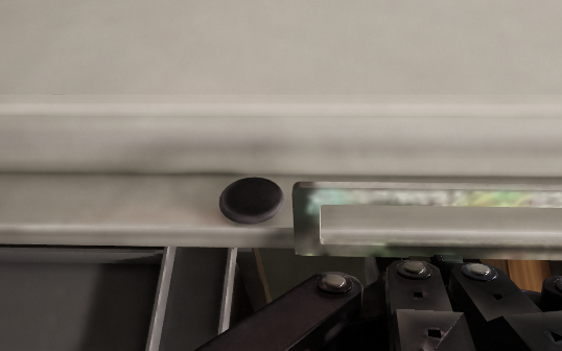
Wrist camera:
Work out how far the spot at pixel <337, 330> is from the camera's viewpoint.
approximately 0.109 meters
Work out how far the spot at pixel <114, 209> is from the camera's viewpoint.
approximately 0.141 meters
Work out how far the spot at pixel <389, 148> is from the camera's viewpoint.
approximately 0.140 meters
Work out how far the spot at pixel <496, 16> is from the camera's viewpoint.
approximately 0.170 meters
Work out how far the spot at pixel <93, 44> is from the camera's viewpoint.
approximately 0.169 meters
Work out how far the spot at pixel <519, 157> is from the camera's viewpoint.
approximately 0.138 meters
